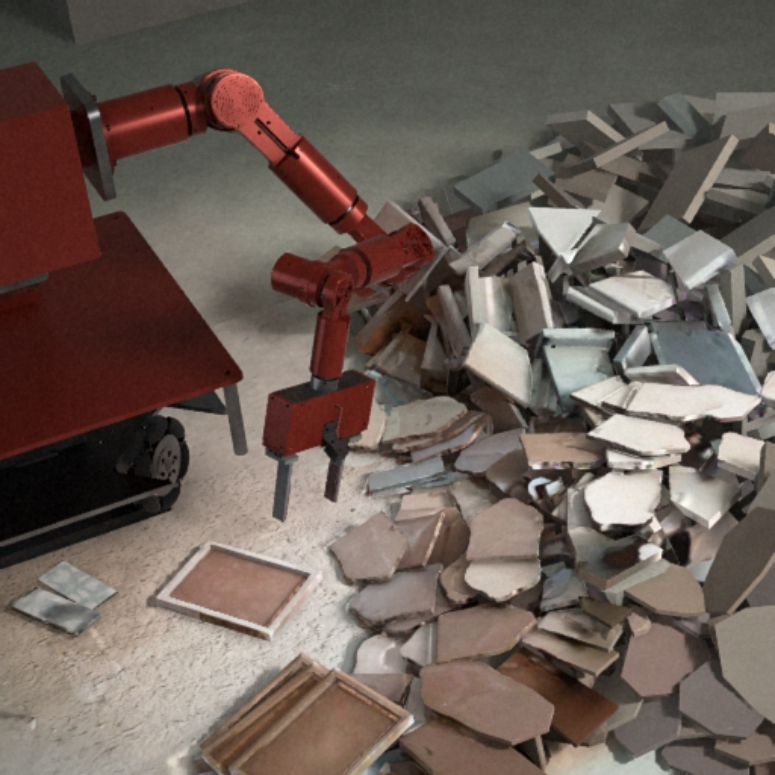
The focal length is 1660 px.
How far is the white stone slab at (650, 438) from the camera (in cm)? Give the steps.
Physical span ≈ 13.1 cm
Opposite edges: (596, 428), (689, 446)
Span in the image = √((689 − 596)² + (446 − 428)²) = 95 px
Depth = focal length × physical span / span in the image = 1660 × 13.1 / 95 = 228.9 cm
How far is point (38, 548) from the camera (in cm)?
239.3
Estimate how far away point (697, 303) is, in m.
2.567
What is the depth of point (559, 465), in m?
2.253
